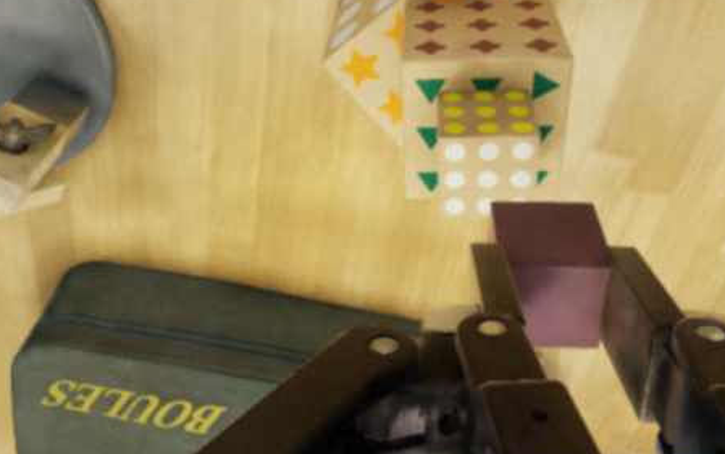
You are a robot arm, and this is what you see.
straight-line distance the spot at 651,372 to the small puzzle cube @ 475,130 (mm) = 95
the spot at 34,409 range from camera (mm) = 431
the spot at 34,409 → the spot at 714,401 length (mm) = 416
